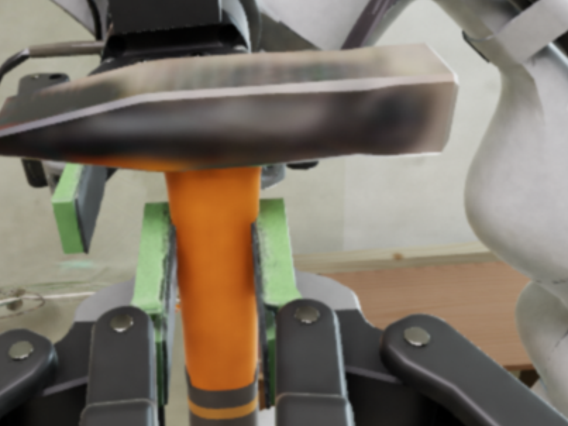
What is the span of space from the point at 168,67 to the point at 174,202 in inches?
1.22

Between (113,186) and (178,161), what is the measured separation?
0.92 m

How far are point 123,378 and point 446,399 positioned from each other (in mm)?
54

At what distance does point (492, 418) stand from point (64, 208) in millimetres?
145

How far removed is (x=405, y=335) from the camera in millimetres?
119

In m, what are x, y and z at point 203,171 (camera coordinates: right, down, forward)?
(-0.018, -0.009, 0.139)

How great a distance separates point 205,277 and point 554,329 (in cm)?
50.9

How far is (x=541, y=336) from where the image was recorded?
0.61m

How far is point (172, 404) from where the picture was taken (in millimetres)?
1341

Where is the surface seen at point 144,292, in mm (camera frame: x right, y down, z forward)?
(-29, 16, 131)

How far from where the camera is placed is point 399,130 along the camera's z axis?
0.14m

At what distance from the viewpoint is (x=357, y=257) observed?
1124 mm

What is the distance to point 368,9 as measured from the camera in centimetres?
35.6

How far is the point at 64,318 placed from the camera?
3.835 ft

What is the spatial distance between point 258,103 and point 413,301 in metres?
0.98

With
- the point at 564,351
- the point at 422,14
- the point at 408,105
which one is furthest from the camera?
the point at 422,14

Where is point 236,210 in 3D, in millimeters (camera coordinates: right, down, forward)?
(-11, -1, 147)

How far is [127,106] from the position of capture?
125 mm

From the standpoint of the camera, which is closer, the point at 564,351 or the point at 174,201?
the point at 174,201

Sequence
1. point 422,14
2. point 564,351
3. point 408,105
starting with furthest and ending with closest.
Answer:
1. point 422,14
2. point 564,351
3. point 408,105

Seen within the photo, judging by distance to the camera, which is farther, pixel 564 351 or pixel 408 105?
pixel 564 351

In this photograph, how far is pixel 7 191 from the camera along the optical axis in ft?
3.26

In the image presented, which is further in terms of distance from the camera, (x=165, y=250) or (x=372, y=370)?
(x=165, y=250)
